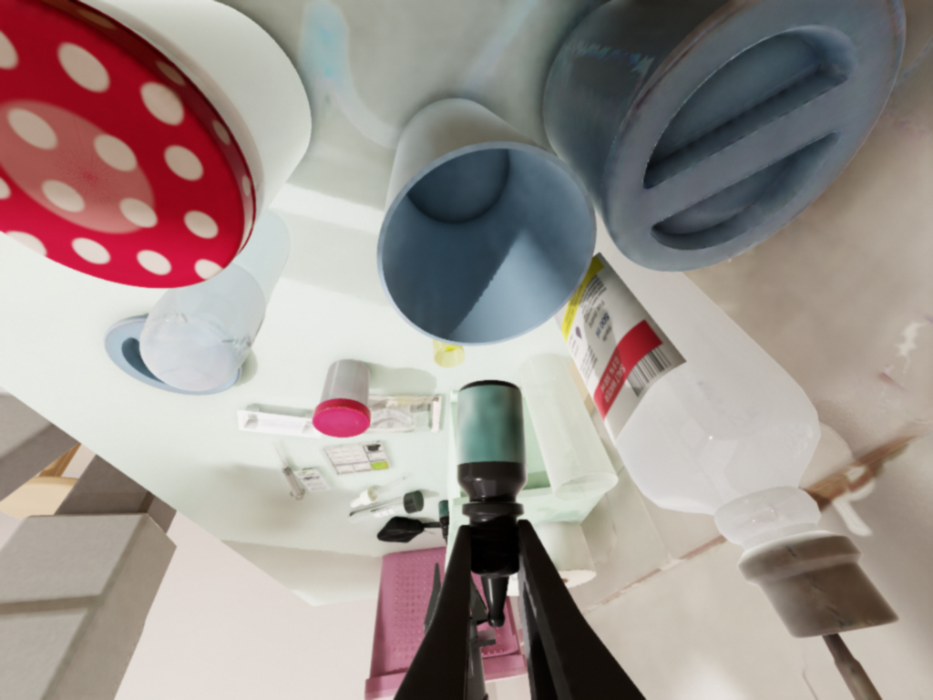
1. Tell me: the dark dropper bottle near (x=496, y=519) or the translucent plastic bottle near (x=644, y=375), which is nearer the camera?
Going with the dark dropper bottle.
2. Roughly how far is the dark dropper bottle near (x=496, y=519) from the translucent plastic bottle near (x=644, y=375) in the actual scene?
Somewhere around 96 millimetres.
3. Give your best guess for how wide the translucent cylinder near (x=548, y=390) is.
51 millimetres
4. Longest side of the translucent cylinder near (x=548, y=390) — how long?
Looks like 137 millimetres.
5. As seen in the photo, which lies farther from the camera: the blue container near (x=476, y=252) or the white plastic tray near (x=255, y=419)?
I'd go with the white plastic tray.
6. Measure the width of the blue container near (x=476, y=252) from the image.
Roughly 84 millimetres.
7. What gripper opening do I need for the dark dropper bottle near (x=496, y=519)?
roughly 18 millimetres
